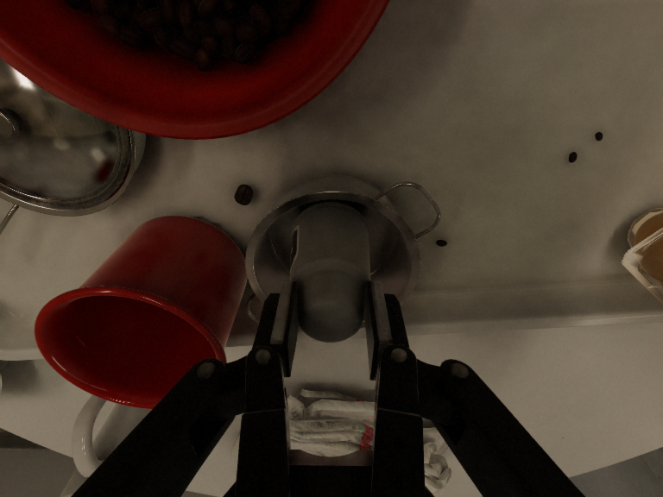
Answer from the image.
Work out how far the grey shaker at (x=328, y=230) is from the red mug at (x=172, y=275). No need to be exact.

Approx. 8 cm

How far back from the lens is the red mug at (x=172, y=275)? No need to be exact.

Approx. 17 cm

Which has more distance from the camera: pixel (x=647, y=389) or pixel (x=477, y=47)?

Pixel (x=647, y=389)

